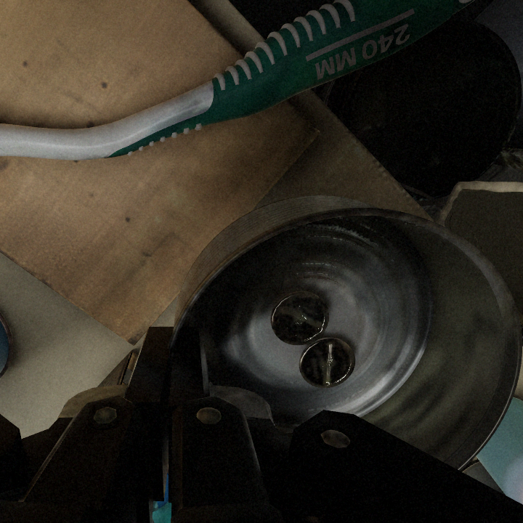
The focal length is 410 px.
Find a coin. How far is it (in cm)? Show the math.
Position in the image: (287, 322)
Opposite edges: (271, 317), (329, 317)
Size in pixels = 329 − 271 = 58 px
Actual size ≈ 1.8 cm
Distance = focal length × actual size ÷ size in pixels = 410 × 1.8 ÷ 58 = 12.7 cm
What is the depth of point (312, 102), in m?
0.19
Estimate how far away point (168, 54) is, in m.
0.16
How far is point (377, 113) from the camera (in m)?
1.04
